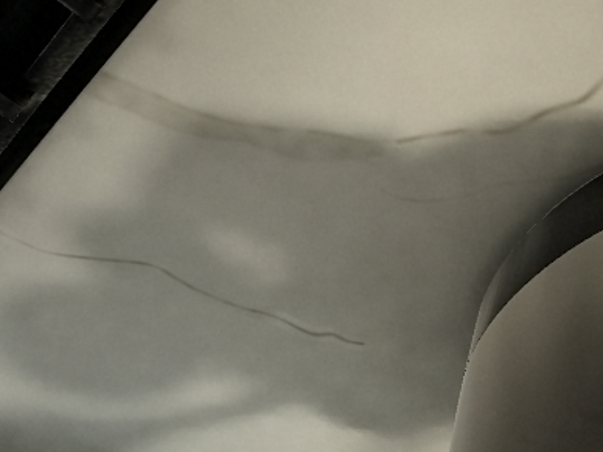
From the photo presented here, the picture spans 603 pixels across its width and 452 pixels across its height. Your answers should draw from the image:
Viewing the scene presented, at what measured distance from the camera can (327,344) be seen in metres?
0.462

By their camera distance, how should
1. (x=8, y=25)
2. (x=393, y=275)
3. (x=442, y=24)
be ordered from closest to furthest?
(x=442, y=24) < (x=8, y=25) < (x=393, y=275)

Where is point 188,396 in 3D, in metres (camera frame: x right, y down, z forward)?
(-0.061, 0.093, 0.513)

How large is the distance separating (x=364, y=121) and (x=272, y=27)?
0.173 ft

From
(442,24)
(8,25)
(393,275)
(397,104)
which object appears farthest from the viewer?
(393,275)

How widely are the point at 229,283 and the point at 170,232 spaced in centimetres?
3.9

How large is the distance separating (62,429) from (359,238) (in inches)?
9.87

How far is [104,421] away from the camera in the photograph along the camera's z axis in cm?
54.4

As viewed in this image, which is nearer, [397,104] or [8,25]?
[397,104]

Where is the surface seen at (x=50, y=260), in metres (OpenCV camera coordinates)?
(-0.122, 0.017, 0.459)

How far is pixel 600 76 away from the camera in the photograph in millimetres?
334

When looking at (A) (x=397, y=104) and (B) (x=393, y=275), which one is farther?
(B) (x=393, y=275)

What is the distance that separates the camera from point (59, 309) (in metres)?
0.483

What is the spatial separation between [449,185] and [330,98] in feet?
0.204

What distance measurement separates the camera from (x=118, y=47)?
14.45 inches

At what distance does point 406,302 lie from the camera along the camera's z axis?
431mm

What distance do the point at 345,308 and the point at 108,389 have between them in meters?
0.160

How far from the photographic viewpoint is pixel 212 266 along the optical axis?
0.440 meters

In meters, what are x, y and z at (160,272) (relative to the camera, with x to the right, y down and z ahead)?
(-0.067, 0.022, 0.450)

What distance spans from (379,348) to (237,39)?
178mm

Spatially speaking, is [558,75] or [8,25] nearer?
[558,75]

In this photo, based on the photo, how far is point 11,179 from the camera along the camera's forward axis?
42.7 cm

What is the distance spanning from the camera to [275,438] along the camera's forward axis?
524mm
